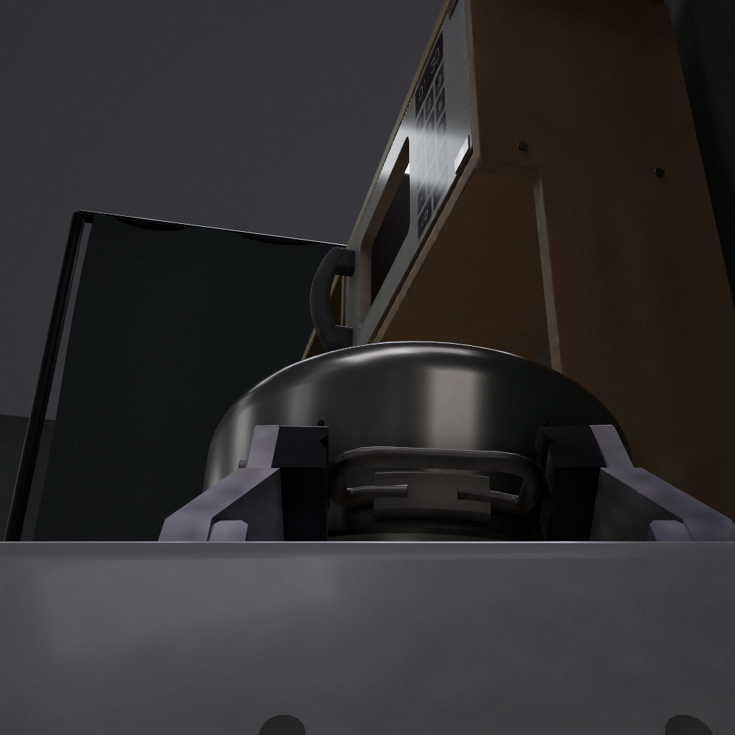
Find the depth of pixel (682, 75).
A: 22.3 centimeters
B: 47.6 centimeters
B

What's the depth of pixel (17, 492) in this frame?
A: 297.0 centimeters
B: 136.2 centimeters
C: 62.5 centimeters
B

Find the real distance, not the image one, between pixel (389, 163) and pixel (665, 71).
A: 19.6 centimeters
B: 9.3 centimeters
A

